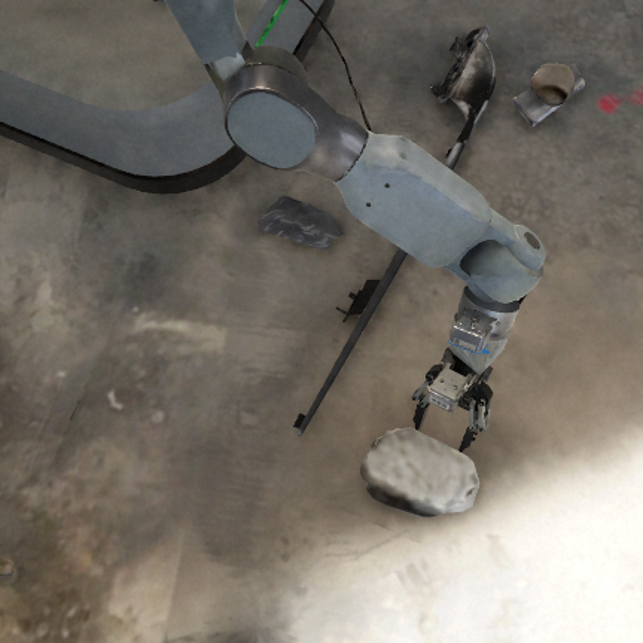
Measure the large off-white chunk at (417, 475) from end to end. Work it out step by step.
Actual span ≈ 16.3 cm
Endpoints: (368, 451), (473, 503)
Span in pixels = √((473 - 368)² + (503 - 451)²) = 117 px
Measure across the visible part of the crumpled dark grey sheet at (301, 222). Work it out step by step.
Actual span ≈ 12.5 cm
Endpoints: (267, 209), (337, 236)
Span in pixels = √((337 - 267)² + (236 - 209)²) = 75 px
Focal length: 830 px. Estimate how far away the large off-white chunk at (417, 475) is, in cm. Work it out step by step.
Distance from the camera = focal length · actual span / span in pixels = 830 · 16.3 / 117 = 115.6 cm
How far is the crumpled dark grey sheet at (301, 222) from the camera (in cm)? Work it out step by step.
Distance from the camera = focal length · actual span / span in pixels = 830 · 12.5 / 75 = 138.3 cm
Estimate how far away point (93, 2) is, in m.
1.18
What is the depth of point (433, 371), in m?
1.13
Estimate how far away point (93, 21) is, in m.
1.17
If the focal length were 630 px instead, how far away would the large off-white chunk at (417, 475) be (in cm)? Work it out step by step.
Distance from the camera = focal length · actual span / span in pixels = 630 · 16.3 / 117 = 87.8 cm
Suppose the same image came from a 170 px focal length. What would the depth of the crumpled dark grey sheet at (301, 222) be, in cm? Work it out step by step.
Distance from the camera = focal length · actual span / span in pixels = 170 · 12.5 / 75 = 28.3 cm
